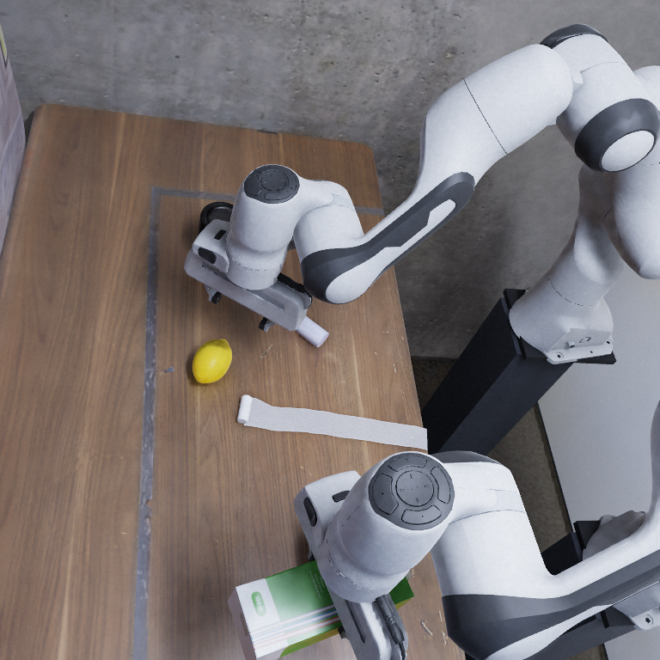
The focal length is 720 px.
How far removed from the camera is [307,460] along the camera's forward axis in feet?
3.85

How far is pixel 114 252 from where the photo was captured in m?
1.32

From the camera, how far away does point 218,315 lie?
129.7cm

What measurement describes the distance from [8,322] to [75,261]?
6.63 inches

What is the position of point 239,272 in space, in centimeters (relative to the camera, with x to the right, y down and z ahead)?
(-12.8, -8.1, 101.4)

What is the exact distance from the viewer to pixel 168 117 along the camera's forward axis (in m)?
1.57

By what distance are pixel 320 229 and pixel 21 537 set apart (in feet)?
1.96

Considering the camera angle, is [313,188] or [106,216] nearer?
[313,188]

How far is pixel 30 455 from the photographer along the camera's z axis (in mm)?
1070

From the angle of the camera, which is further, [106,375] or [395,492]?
[106,375]

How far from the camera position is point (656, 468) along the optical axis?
0.60 meters

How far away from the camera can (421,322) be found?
2301mm

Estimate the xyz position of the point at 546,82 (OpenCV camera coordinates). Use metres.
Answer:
(0.257, -0.295, 0.852)

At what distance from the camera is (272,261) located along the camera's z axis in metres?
1.00

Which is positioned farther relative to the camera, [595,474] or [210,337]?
[595,474]

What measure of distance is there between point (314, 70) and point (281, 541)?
37.94 inches

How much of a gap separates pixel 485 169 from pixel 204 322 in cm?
58.9

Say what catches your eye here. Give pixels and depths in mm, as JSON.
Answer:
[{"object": "white bandage", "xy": [371, 431], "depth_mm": 1232}, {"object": "pale cylinder", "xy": [305, 330], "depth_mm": 1294}, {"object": "lemon", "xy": [215, 365], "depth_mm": 1173}]
